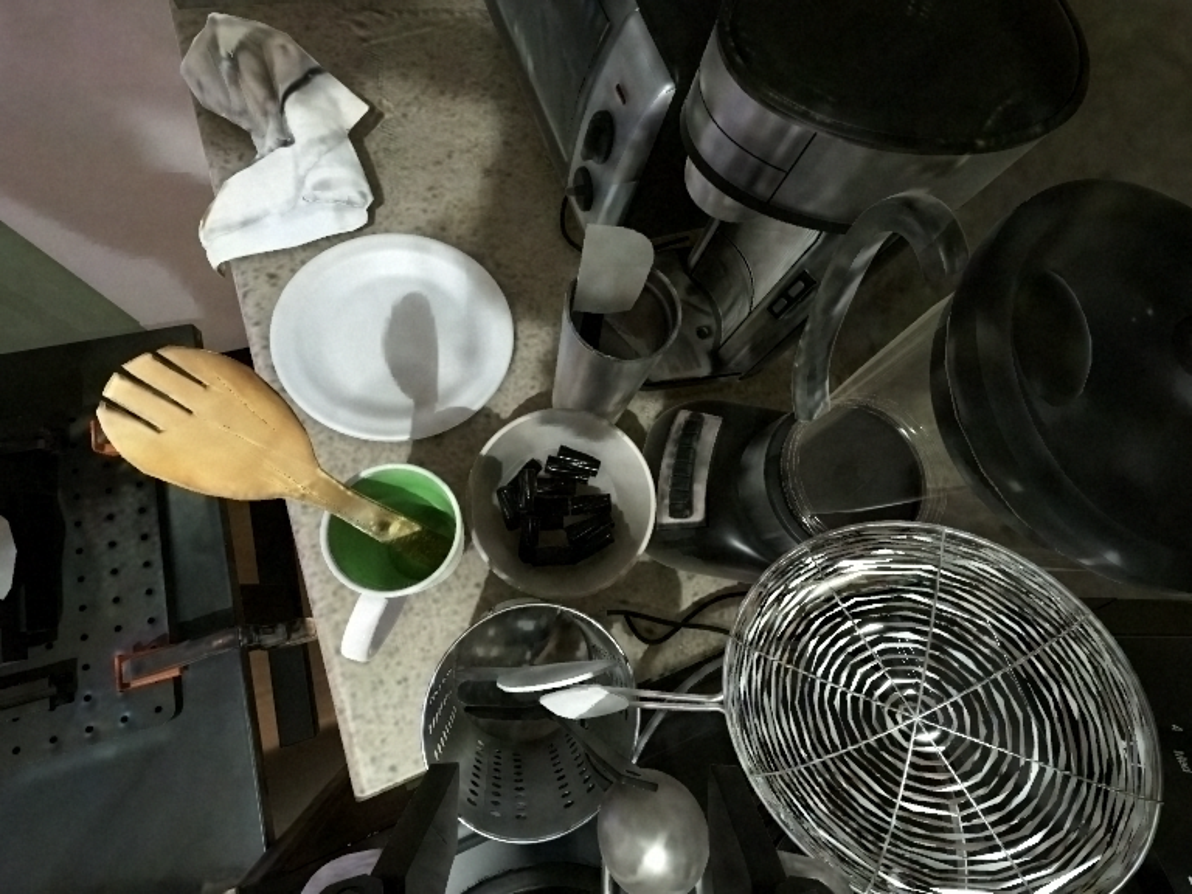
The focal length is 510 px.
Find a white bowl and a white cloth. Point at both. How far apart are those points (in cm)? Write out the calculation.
White bowl: at (616, 457), depth ≈ 46.1 cm
White cloth: at (311, 117), depth ≈ 50.0 cm
Offset in the image plane ≈ 44.7 cm
Depth offset = 50.0 - 46.1 = 3.9 cm
Distance = √(offset in the image plane² + depth offset²) = √(44.7² + 3.9²) = 44.9 cm
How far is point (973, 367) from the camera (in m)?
0.18
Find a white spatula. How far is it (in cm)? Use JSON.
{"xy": [626, 261], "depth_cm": 32.3}
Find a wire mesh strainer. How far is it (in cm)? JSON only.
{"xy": [1140, 835], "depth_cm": 17.3}
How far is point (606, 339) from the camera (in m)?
0.46
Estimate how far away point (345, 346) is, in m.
0.50
